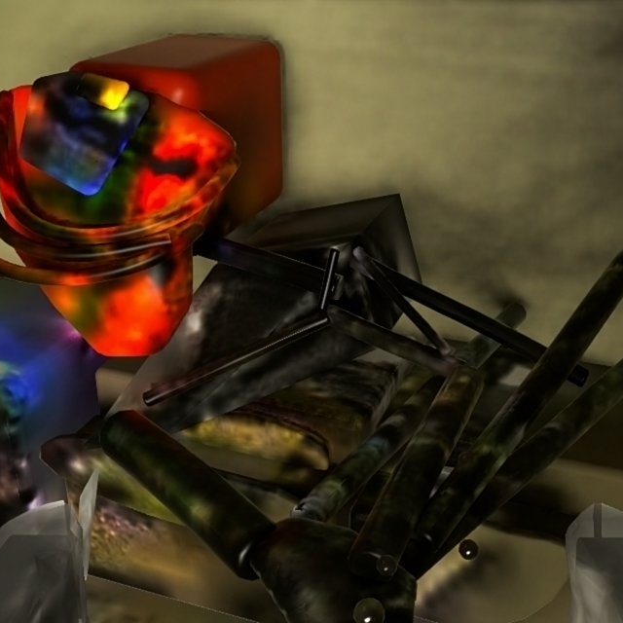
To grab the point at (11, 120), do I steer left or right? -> left
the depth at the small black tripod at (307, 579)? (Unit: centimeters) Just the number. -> 22.3
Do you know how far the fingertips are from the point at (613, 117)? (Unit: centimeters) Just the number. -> 27.7
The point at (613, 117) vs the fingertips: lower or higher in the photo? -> higher
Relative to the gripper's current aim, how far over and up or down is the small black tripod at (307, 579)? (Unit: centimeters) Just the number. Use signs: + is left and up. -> (0.7, -5.3)
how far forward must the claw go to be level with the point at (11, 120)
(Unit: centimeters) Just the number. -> 22.1
